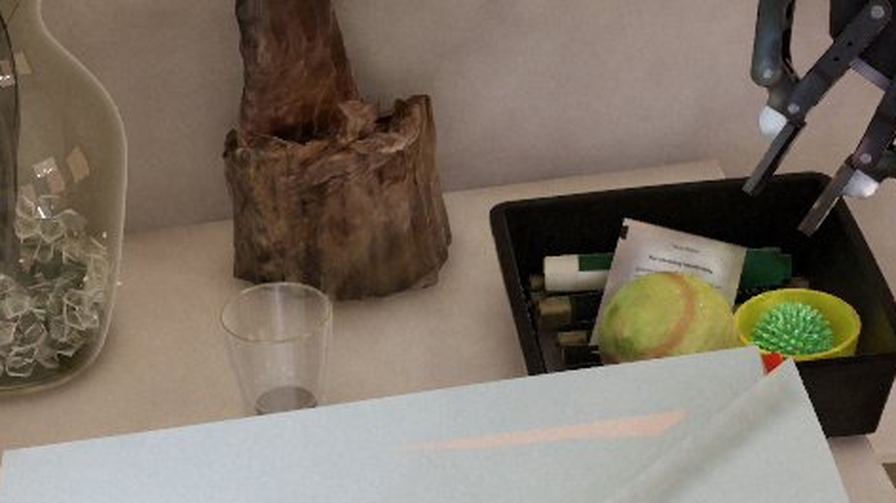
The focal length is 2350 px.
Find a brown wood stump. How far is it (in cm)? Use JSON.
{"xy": [378, 186], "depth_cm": 114.4}
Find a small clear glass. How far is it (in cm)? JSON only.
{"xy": [283, 372], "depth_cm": 104.9}
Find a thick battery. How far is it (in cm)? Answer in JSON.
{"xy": [545, 312], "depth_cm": 114.0}
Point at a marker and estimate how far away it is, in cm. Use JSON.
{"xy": [578, 276], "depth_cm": 114.3}
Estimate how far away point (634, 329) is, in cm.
105.1
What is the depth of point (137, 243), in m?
1.233
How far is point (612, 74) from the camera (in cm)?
124.2
